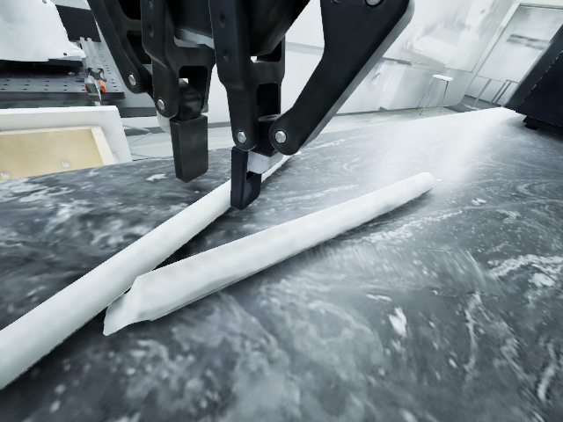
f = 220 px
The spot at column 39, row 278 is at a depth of 8.9 cm.
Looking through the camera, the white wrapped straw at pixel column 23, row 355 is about 6.4 cm away.
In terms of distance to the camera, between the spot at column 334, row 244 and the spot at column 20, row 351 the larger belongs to the spot at column 334, row 244.
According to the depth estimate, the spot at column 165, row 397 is 6.9 cm from the camera.
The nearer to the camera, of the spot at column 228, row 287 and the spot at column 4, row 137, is the spot at column 228, row 287.
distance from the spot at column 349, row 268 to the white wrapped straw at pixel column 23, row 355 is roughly 12.3 cm
